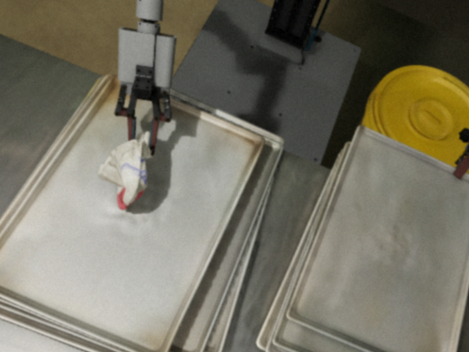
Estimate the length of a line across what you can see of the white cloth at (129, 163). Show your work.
Actual span ≈ 8.3 cm
Endpoints: (118, 146), (146, 187)
Span in pixels = √((146 − 118)² + (187 − 146)²) = 50 px
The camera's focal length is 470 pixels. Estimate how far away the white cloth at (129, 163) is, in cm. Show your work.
Depth = focal length × actual span / span in pixels = 470 × 8.3 / 50 = 78.0 cm
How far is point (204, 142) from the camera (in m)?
0.920
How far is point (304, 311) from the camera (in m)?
0.862
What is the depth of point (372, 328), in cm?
88.0
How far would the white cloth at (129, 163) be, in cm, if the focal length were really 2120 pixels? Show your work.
Depth = focal length × actual span / span in pixels = 2120 × 8.3 / 50 = 351.9 cm
